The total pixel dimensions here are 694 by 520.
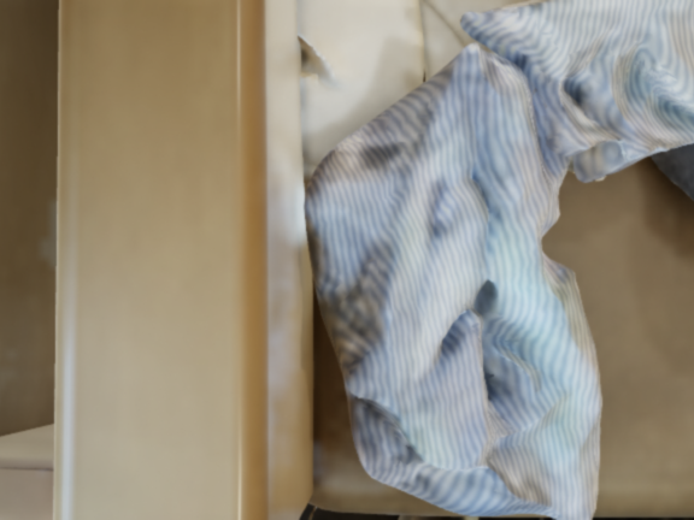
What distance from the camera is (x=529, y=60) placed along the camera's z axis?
61.5 centimetres

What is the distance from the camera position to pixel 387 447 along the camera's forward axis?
0.620 m

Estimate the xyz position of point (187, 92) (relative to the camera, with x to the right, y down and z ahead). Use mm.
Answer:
(-78, -83, 471)

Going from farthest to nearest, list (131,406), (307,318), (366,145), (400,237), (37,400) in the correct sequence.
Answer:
1. (37,400)
2. (307,318)
3. (366,145)
4. (400,237)
5. (131,406)

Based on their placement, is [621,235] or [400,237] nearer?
[400,237]

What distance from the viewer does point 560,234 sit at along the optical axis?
0.703 metres

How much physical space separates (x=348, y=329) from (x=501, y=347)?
0.338 ft

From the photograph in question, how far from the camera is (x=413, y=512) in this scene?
0.726 meters

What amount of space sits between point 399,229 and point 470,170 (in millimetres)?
63

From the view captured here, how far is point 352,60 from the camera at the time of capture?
654 mm

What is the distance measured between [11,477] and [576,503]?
1.136ft

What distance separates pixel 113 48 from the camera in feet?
1.556

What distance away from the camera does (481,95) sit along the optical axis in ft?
1.931

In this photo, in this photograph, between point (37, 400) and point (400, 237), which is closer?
point (400, 237)

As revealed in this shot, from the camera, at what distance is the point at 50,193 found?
2.629 ft

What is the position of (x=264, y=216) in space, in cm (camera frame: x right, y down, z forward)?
(-4.1, -2.2, 47.8)

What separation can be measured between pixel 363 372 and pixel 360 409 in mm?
76
